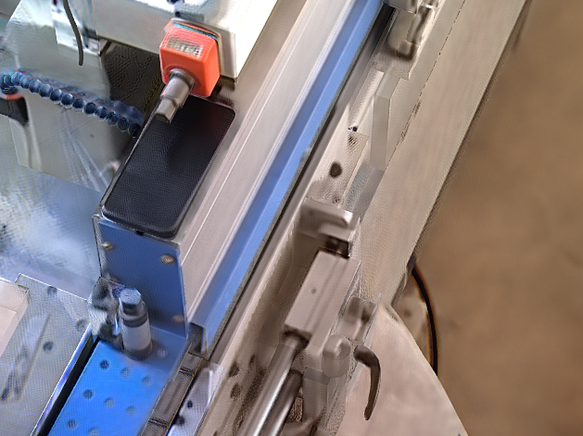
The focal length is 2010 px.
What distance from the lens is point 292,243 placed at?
7.177 ft

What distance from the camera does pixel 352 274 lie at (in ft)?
6.971

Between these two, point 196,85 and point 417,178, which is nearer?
point 196,85

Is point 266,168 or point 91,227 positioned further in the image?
point 91,227

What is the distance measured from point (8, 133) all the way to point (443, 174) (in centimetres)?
78.5

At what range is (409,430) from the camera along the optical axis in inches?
97.80

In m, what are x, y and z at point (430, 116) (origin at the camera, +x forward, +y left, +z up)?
(2.704, -0.187, 0.137)

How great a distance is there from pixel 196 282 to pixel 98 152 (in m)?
0.254

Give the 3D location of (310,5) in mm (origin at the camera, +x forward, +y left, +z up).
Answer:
(1974, -18, 210)

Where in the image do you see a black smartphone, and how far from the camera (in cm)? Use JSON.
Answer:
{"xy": [158, 204], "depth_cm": 182.1}

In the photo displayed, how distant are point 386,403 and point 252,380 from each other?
0.902 ft

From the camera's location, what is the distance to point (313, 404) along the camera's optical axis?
216.8 cm

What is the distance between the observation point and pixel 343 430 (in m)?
2.401

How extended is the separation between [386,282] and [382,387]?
40.7 cm

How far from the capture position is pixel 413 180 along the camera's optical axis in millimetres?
2756

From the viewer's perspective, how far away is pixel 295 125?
206.2 cm

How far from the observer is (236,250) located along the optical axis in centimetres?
198.6
